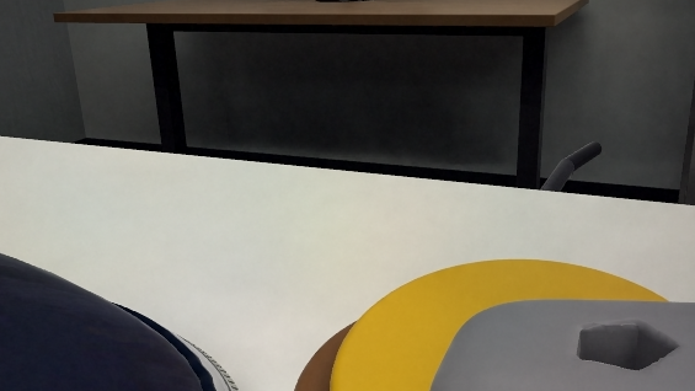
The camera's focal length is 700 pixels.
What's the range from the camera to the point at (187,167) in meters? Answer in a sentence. The camera is 0.383 metres from the point at (187,167).
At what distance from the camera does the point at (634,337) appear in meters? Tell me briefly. Around 0.057 metres.
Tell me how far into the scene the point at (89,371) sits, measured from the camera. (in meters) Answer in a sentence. It's about 0.144 metres away.
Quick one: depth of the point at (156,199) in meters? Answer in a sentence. I'd estimate 0.334 metres.
